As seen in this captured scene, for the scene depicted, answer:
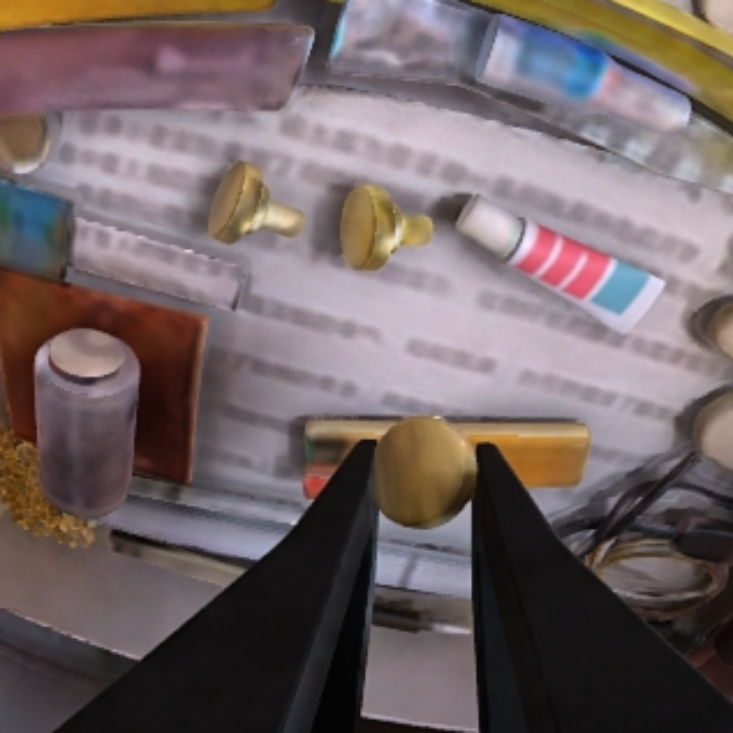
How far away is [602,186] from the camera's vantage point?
133 millimetres

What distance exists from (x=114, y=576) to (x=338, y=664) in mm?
157

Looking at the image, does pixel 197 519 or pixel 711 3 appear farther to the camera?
pixel 197 519

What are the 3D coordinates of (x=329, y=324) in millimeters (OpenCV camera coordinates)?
(-9, -10, 161)

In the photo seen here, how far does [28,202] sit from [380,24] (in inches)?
3.74

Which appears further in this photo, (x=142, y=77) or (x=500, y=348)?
(x=500, y=348)

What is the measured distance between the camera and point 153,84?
0.115 meters

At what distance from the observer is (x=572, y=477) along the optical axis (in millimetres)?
171

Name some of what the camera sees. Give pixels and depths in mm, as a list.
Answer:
- brass-colored knob [415, 452]: 99 mm

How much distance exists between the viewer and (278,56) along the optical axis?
11.0 centimetres

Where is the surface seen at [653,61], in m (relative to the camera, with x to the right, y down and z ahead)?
(0.048, -0.053, 0.096)

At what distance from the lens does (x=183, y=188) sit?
143 millimetres

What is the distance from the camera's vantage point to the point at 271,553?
7.2 centimetres

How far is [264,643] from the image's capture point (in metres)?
0.056

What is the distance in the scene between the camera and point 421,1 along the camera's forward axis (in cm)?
10.2

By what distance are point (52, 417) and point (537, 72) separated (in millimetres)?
128

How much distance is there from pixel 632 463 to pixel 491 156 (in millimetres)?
102

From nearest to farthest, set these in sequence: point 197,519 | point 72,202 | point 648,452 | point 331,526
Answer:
point 331,526, point 72,202, point 648,452, point 197,519
